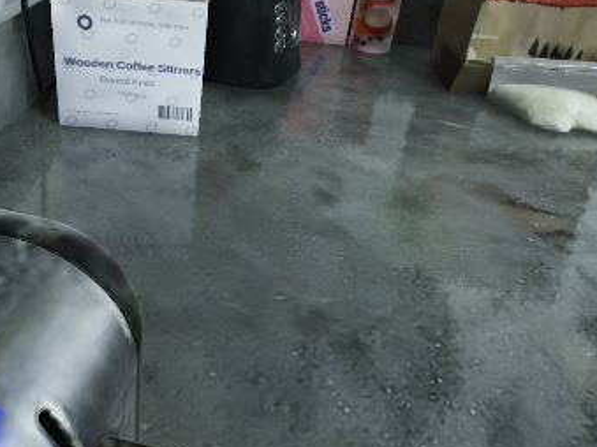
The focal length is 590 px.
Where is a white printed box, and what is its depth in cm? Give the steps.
Location: (104, 39)
Edge pixels: (54, 45), (203, 57)
Size in pixels = √((203 - 54)² + (57 - 45)²) = 149 px
True size ≈ 14.2 cm
Distance = focal length × true size / size in pixels = 590 × 14.2 / 149 = 56.2 cm
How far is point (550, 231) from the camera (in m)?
0.56
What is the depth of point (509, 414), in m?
0.37
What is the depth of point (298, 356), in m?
0.39
